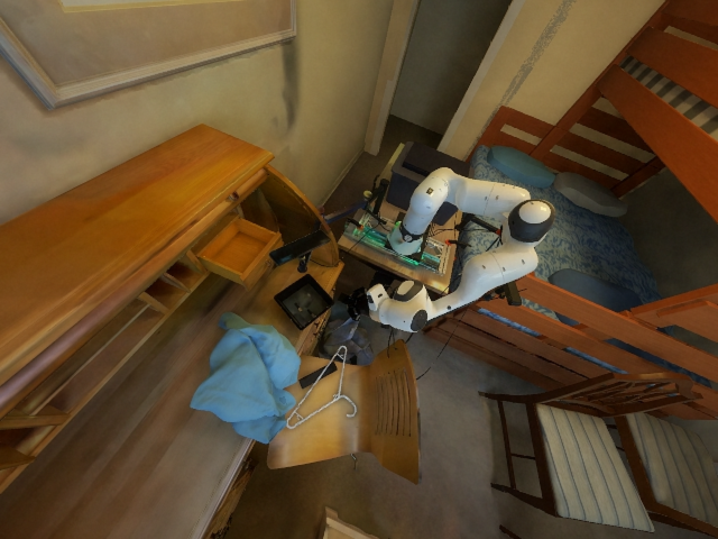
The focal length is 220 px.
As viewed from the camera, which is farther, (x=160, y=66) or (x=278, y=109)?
(x=278, y=109)

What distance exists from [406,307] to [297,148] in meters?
1.27

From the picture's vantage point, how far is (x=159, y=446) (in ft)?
1.94

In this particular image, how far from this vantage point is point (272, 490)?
3.716 feet

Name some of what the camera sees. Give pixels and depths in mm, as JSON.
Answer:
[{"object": "black tray", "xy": [302, 290], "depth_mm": 904}, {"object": "dining chair", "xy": [574, 460], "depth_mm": 1057}, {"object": "blue cloth", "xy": [257, 359], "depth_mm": 646}]

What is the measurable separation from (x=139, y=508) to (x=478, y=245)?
6.012ft

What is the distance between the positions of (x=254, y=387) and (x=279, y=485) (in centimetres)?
97.6

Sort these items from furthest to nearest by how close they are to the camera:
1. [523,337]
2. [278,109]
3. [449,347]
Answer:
[449,347]
[523,337]
[278,109]

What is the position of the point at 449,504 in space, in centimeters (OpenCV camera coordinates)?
(52.0, 135.3, 123.8)

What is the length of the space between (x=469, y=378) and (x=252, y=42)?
221.5 centimetres

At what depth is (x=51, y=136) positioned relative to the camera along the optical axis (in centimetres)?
45.0

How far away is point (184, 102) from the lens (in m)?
0.66

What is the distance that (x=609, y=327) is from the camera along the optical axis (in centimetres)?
96.5

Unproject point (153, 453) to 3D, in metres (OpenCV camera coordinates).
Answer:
(-0.557, 0.496, 0.582)

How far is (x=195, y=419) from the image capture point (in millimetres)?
633

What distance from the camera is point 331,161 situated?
80.18 inches

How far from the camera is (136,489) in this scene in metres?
0.54

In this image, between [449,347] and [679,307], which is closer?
[679,307]
